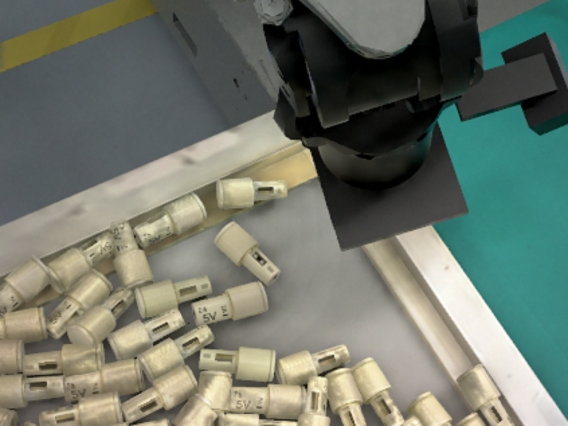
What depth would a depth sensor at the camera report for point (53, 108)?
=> 1.470 metres
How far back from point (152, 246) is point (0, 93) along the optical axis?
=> 0.885 metres
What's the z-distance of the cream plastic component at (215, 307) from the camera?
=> 0.560 metres
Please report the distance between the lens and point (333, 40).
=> 0.311 metres
